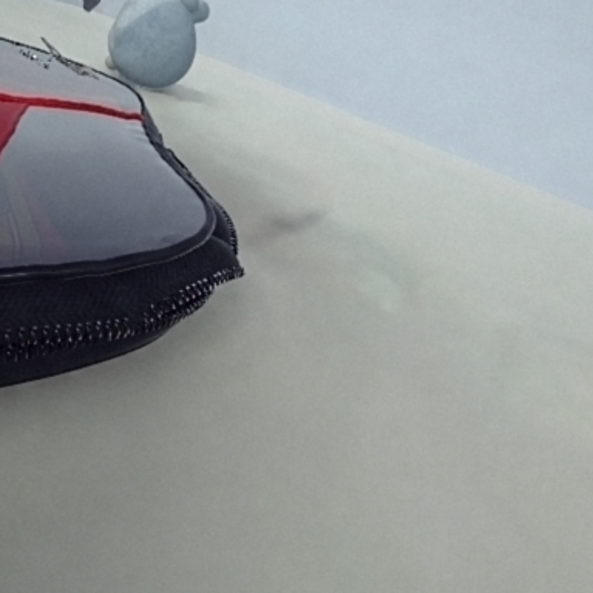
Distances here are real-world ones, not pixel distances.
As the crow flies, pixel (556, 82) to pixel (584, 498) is 28.7 inches.
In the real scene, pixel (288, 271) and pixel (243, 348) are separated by 2.1 inches, point to point.
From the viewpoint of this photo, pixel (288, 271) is 6.4 inches away.
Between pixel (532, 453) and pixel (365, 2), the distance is 30.2 inches.
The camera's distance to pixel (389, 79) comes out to 27.8 inches.
